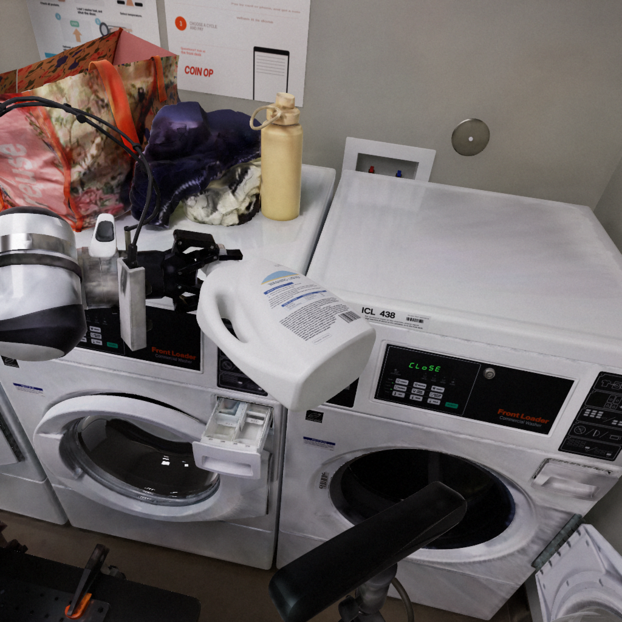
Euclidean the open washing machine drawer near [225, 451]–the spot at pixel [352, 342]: 44.8 cm
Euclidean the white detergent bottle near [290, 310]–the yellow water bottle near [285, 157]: 48.9 cm
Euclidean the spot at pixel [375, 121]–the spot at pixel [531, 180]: 50.7 cm
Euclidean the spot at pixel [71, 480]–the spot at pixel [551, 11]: 171.6 cm
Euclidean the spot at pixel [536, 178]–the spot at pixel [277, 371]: 120.5 cm
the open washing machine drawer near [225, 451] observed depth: 88.3 cm
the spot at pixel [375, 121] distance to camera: 136.7 cm
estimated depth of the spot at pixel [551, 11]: 113.3 cm
